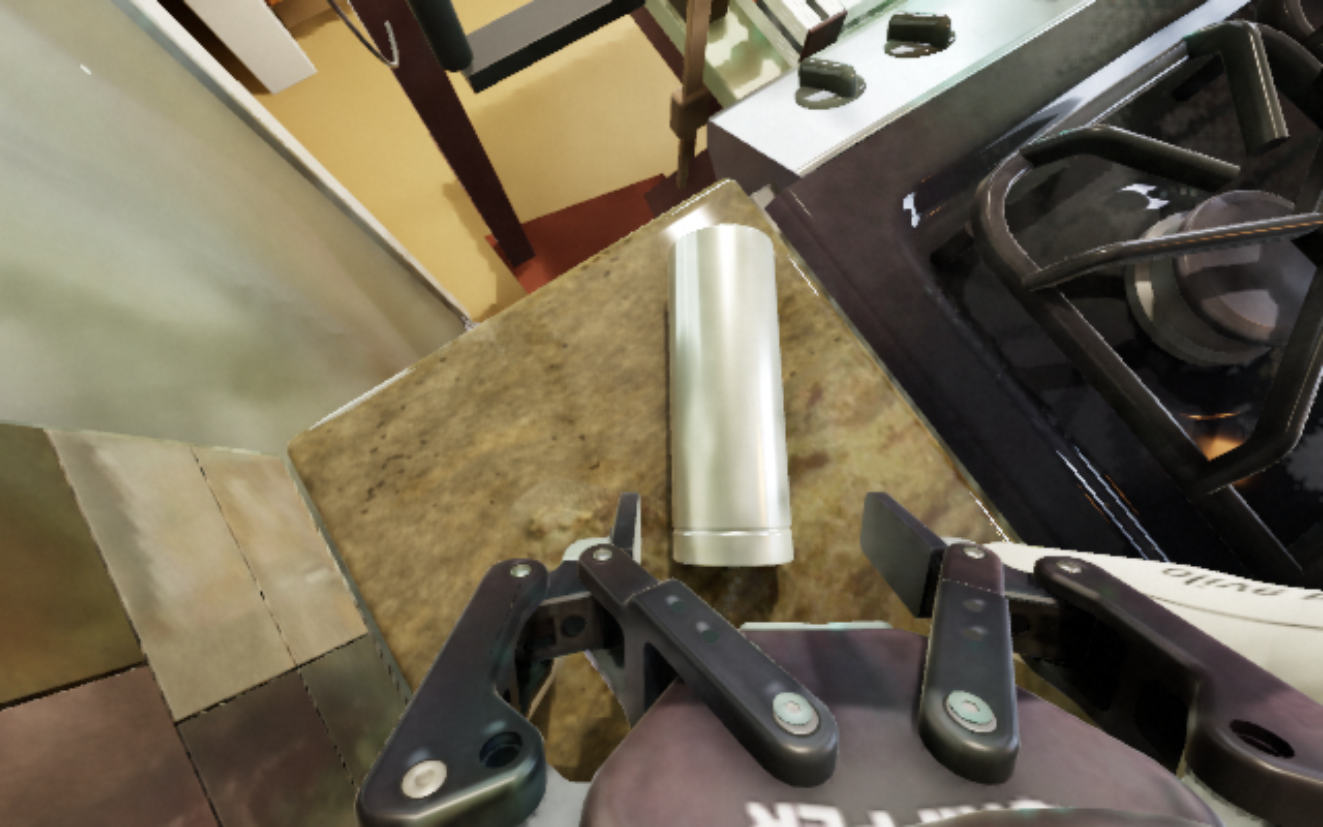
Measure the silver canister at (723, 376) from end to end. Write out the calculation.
Physical size ≈ 15.1 cm
Edge pixels: (716, 225), (734, 566)
Apparent size = √((734 - 716)² + (566 - 225)²) = 341 px
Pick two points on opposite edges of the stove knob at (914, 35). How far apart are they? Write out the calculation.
Physical size ≈ 4.4 cm
Edge pixels: (887, 33), (956, 38)
Apparent size = √((956 - 887)² + (38 - 33)²) = 69 px
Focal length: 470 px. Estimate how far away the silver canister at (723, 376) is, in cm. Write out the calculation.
Depth = focal length × physical size / apparent size = 470 × 15.1 / 341 = 20.8 cm
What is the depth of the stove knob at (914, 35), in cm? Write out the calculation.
Depth = focal length × physical size / apparent size = 470 × 4.4 / 69 = 30.0 cm
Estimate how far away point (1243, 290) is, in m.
0.23
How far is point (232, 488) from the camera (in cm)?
20.7
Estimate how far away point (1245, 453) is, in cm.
20.1
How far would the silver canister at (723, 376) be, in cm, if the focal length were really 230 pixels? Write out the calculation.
Depth = focal length × physical size / apparent size = 230 × 15.1 / 341 = 10.2 cm
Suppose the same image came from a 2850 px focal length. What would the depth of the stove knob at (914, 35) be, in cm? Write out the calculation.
Depth = focal length × physical size / apparent size = 2850 × 4.4 / 69 = 181.7 cm
